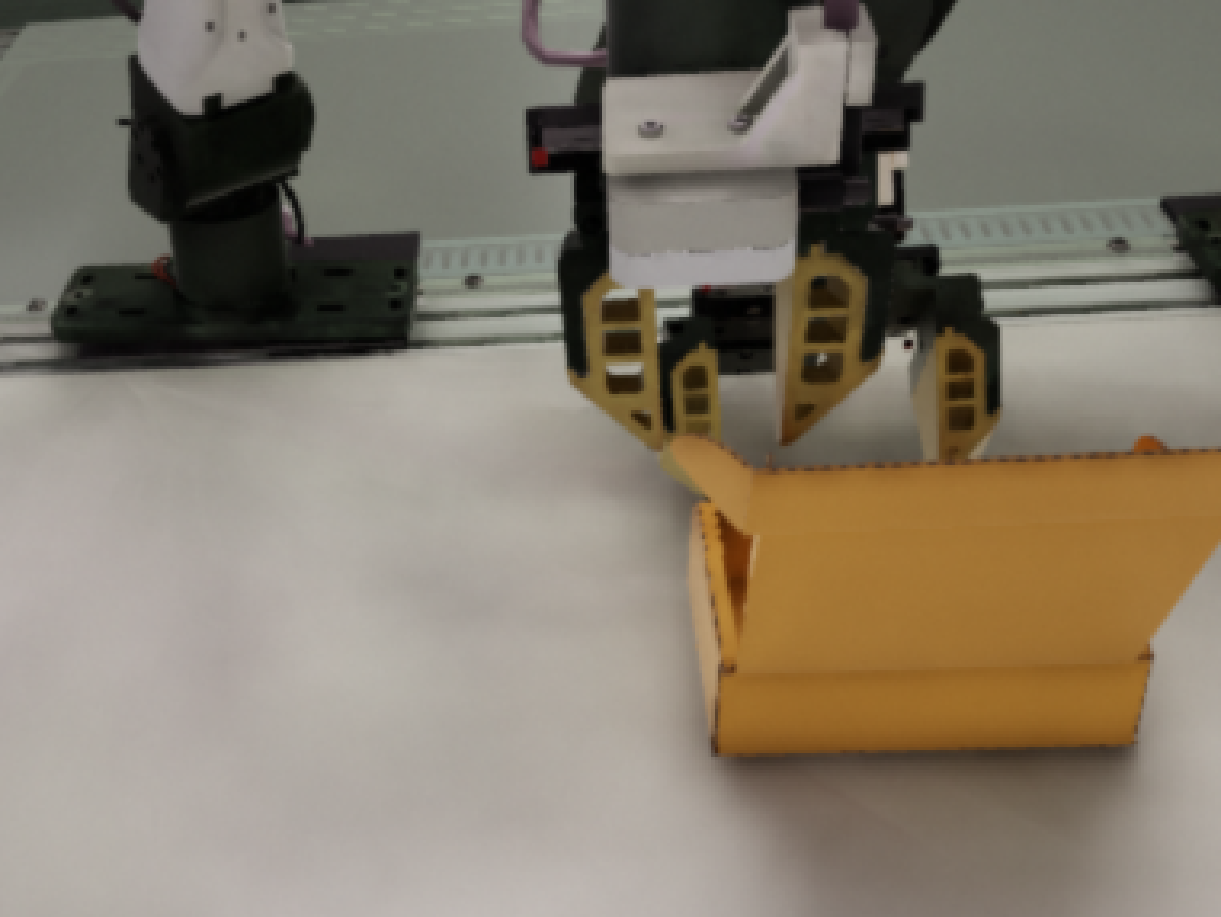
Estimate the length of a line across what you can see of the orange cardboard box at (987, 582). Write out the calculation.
Physical span ≈ 17.4 cm
Edges: (692, 604), (1204, 566)
Span in the image = √((1204 - 692)² + (604 - 566)²) = 513 px
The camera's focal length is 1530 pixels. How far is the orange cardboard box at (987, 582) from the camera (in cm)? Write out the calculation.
Distance = focal length × physical span / span in the image = 1530 × 17.4 / 513 = 51.9 cm
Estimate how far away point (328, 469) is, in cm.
73.7
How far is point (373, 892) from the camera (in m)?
0.53
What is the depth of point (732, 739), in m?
0.56
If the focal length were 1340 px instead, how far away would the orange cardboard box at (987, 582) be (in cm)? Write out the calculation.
Distance = focal length × physical span / span in the image = 1340 × 17.4 / 513 = 45.5 cm
